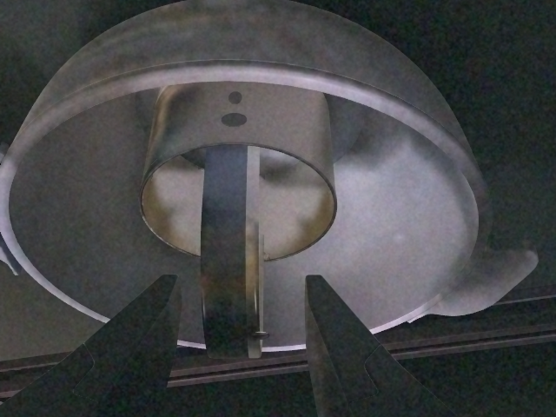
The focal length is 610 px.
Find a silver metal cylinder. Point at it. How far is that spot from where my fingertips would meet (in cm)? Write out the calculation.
Where the fingertips would meet: at (242, 284), depth ~ 15.3 cm
Silver metal cylinder: at (210, 222), depth ~ 13.5 cm
Ahead = object depth - fingertip depth = 13.5 - 15.3 = -1.8 cm
Right of the fingertips ~ -0.6 cm
Down from the fingertips ~ -1.6 cm
Total distance = sqrt(ahead**2 + right**2 + down**2) = sqrt((-1.8)**2 + (-0.6)**2 + (-1.6)**2) = 2.5 cm
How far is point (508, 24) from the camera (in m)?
0.165
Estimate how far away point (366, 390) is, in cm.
10.2
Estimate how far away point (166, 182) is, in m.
0.187
